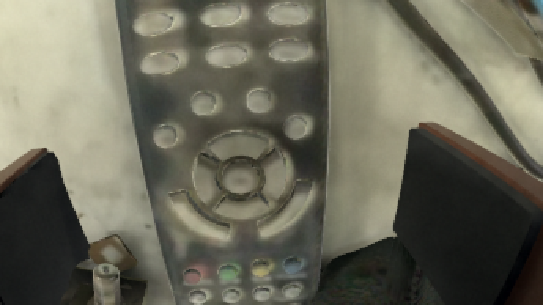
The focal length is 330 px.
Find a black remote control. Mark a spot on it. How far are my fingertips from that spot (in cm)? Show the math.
Where the fingertips would meet: at (238, 195), depth ~ 6.6 cm
Black remote control: at (211, 96), depth ~ 8.2 cm
Forward = object depth - fingertip depth = 8.2 - 6.6 = 1.6 cm
Right of the fingertips ~ -0.6 cm
Down from the fingertips ~ -2.4 cm
Straight-line distance = sqrt(forward**2 + right**2 + down**2) = sqrt(1.6**2 + (-0.6)**2 + (-2.4)**2) = 2.9 cm
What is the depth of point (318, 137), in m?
0.087
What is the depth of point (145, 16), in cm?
7.2
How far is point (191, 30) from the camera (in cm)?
7.6
